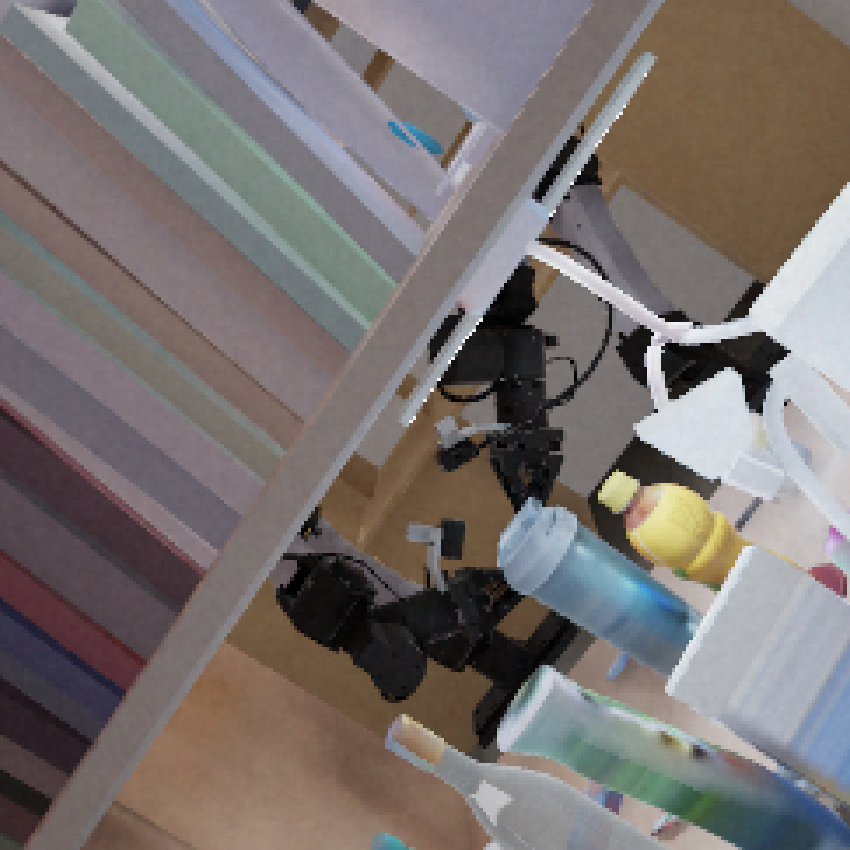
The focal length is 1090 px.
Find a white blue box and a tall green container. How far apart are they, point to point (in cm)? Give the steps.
White blue box: at (830, 715), depth ≈ 73.5 cm
Tall green container: at (809, 827), depth ≈ 73.4 cm
Offset in the image plane ≈ 7.7 cm
Depth offset = 73.5 - 73.4 = 0.1 cm
Straight-line distance = √(offset in the image plane² + depth offset²) = √(7.7² + 0.1²) = 7.7 cm
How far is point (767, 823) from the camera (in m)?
0.729
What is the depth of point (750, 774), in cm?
72.7
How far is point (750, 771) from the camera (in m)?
0.730
